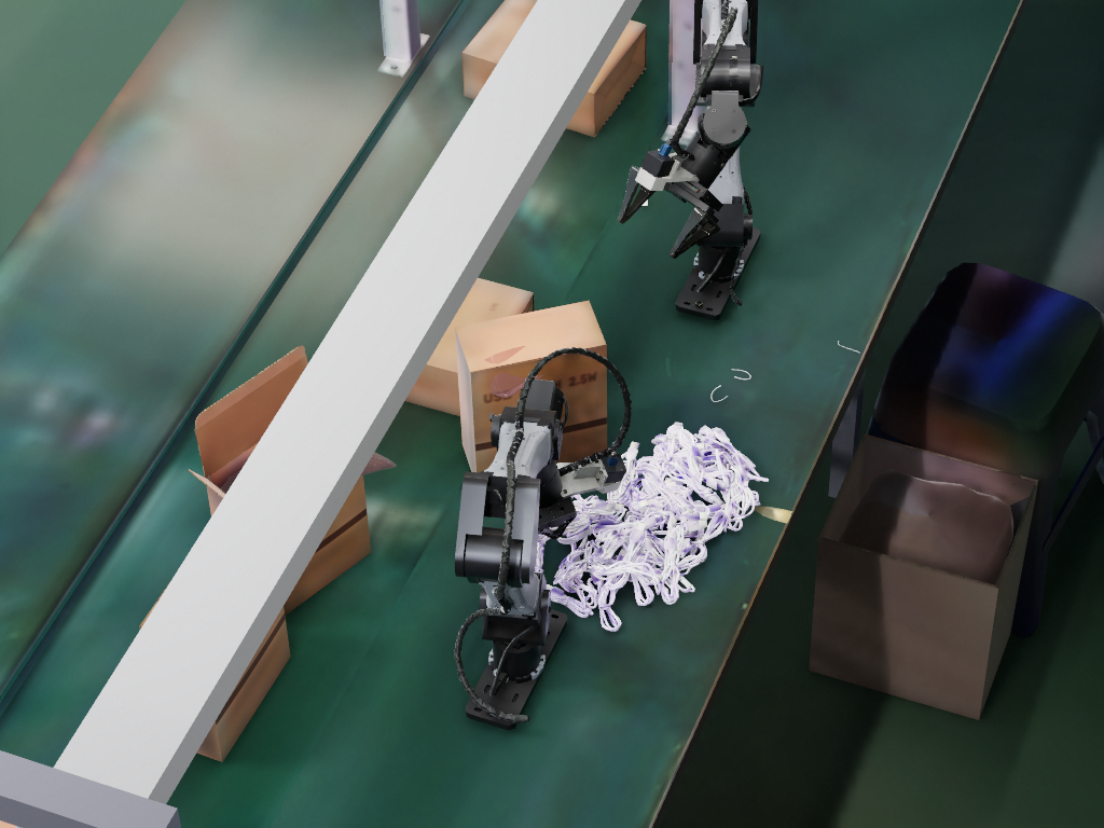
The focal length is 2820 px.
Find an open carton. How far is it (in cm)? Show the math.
Pixel: (946, 540)
Edges: (885, 693), (949, 456)
Size in pixels = √((949 − 885)² + (693 − 456)²) = 245 px
Actual size ≈ 40.6 cm
Distance from the camera = focal length × actual size ÷ size in pixels = 2820 × 40.6 ÷ 245 = 467.3 cm
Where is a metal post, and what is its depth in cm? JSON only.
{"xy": [398, 38], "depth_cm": 454.1}
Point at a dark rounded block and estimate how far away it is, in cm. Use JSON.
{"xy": [971, 357], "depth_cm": 455.3}
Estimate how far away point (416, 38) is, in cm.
456.7
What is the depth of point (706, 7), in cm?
396.4
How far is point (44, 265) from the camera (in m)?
4.26
